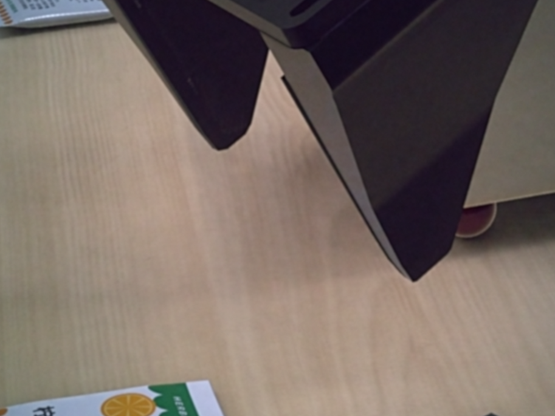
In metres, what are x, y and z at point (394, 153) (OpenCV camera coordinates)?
(0.025, -0.011, 0.462)

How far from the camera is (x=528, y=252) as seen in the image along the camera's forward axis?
0.802 m

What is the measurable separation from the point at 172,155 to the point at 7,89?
11.1 centimetres

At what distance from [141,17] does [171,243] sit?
29.0 cm

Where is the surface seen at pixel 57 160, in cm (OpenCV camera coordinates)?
(-9.0, -2.0, 89.7)

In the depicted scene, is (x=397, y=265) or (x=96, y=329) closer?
(x=397, y=265)

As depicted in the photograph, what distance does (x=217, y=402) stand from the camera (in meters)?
0.703

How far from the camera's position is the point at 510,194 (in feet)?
2.599

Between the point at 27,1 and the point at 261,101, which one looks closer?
the point at 261,101

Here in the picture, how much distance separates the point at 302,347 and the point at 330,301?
0.115 ft

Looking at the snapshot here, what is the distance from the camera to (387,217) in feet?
1.552

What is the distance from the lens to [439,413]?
699 millimetres

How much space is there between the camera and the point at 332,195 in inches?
33.65

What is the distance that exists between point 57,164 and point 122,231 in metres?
0.072

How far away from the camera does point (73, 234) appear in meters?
0.832

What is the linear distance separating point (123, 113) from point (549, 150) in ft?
0.731

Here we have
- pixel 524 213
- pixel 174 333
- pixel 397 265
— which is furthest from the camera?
pixel 524 213

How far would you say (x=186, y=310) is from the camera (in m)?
0.771

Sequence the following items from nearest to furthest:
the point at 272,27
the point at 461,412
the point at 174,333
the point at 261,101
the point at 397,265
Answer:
the point at 272,27, the point at 397,265, the point at 461,412, the point at 174,333, the point at 261,101

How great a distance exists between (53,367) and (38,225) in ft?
0.376

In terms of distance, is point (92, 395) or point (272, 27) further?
point (92, 395)

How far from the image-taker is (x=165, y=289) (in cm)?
78.7

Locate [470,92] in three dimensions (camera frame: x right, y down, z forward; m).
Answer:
(0.041, -0.025, 0.468)
